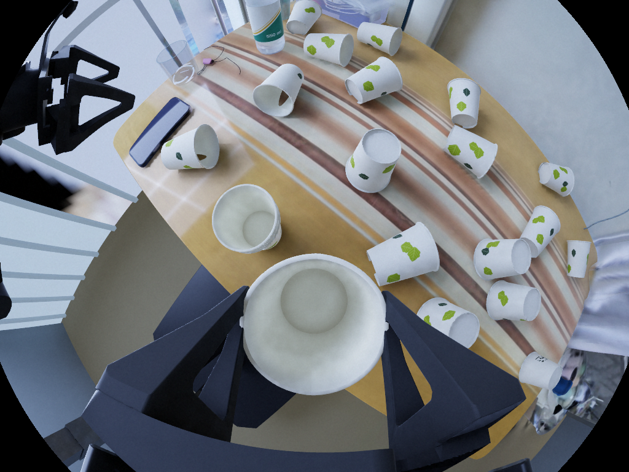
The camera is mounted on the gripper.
(1) how far between the point at column 425, row 236 and the white leaf-print cup at column 387, row 77
In mm, please.
Solution: approx 271 mm
(2) how far between the dark smartphone at column 155, row 136 and the point at column 274, row 85
In mm, please.
Solution: approx 262 mm
(3) how far between the point at column 529, row 317 and the point at column 414, row 320
In mm, please.
Solution: approx 351 mm
